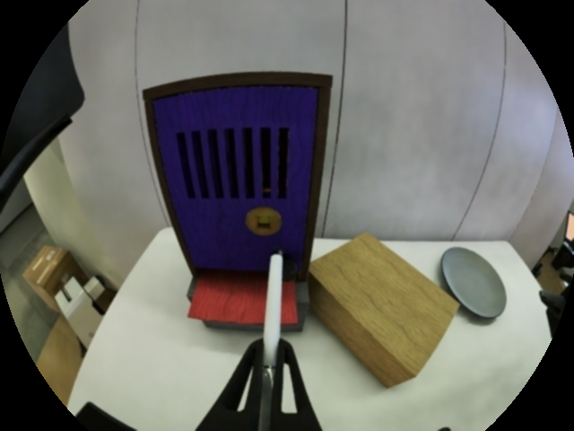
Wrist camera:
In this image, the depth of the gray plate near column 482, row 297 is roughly 278 mm.
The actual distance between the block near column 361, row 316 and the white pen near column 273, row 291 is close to 160 mm.
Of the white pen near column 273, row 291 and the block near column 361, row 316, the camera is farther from the block.
